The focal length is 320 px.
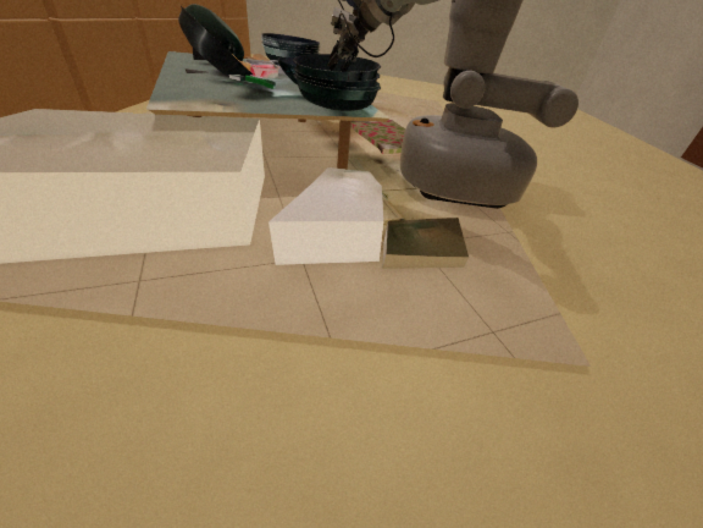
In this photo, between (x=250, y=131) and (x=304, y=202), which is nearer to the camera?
(x=304, y=202)

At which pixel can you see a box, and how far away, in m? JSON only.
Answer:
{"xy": [430, 246], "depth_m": 0.997}

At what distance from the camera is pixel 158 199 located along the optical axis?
859 millimetres

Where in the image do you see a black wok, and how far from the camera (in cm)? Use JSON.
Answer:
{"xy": [220, 53], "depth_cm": 135.9}

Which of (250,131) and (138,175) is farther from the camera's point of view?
(250,131)

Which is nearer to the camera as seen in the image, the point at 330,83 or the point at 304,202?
the point at 304,202

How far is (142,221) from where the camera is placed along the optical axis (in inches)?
34.83

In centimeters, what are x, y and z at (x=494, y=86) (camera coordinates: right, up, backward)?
(55.0, 67.5, -117.0)

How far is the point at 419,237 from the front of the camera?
102.3 cm

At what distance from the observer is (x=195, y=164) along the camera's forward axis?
0.87m

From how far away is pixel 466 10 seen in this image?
103.0 cm

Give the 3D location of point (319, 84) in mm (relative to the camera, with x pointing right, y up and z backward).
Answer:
(-104, 627, -1135)

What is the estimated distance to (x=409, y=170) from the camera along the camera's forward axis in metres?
1.31

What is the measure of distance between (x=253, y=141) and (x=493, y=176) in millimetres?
865

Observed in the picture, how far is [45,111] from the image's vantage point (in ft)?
3.49

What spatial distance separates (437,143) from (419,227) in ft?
1.21

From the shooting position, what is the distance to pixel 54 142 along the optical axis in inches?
35.20

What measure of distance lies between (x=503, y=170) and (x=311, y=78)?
765 millimetres

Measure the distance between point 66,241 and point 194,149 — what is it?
38.6 centimetres
